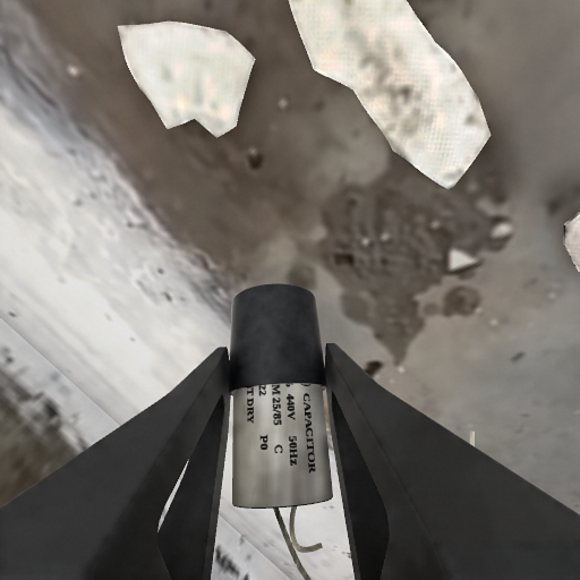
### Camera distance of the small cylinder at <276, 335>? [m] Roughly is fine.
Approximately 0.10 m

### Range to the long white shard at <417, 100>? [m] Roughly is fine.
Approximately 0.11 m

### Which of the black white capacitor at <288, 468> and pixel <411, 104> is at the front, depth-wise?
The black white capacitor at <288, 468>

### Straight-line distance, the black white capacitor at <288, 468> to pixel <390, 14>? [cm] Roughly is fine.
Approximately 12 cm

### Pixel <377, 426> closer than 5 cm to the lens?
No

